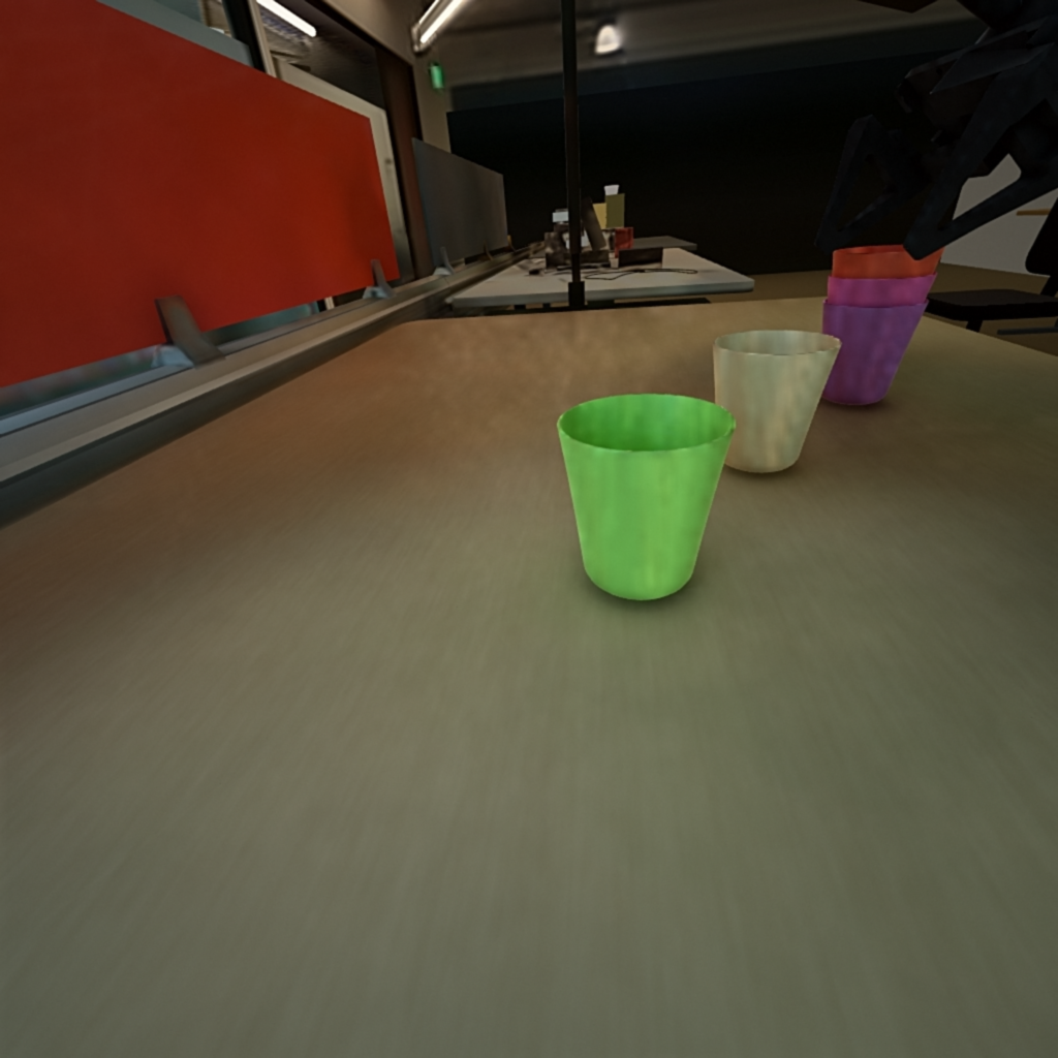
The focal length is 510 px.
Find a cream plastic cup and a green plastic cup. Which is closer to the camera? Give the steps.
Cream plastic cup: pixel (765, 439), depth ≈ 34.1 cm
Green plastic cup: pixel (633, 462), depth ≈ 20.0 cm
Compare the depths: 20.0 < 34.1
Closer: green plastic cup
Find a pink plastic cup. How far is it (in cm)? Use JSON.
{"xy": [843, 296], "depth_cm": 42.6}
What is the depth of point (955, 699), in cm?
19.1
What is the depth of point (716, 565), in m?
0.27
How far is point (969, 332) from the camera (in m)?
0.67
